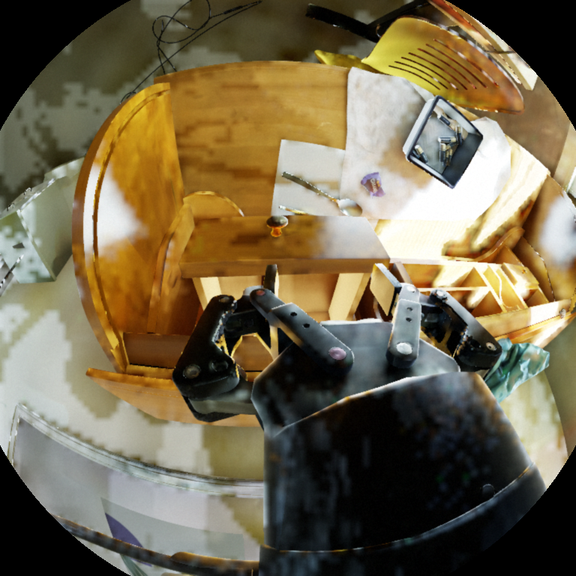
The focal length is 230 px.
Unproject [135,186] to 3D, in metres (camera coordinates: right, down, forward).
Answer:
(-0.225, -0.150, 0.257)

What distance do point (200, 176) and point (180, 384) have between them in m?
0.486

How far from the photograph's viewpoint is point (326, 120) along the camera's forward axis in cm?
36.0

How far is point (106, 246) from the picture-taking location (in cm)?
21.0

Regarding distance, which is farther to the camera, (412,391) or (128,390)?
(128,390)

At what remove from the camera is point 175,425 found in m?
0.409

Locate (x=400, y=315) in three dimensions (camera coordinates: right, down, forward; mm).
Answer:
(49, 12, 89)

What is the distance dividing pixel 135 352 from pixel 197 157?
1.289ft

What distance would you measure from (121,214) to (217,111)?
277 mm

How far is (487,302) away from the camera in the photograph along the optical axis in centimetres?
41.3

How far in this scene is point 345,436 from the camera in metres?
0.034

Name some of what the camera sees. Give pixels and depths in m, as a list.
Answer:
- black tray (463, 156): 0.360 m
- spoon (347, 208): 0.510 m
- white paper (310, 166): 0.436 m
- purple packet (373, 183): 0.449 m

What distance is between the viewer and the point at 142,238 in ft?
0.970

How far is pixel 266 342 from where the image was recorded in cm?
11.6

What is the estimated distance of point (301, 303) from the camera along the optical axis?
36.7cm

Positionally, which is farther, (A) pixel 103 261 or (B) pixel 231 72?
(B) pixel 231 72

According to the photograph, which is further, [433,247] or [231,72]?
[433,247]

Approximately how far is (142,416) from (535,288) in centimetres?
122.1
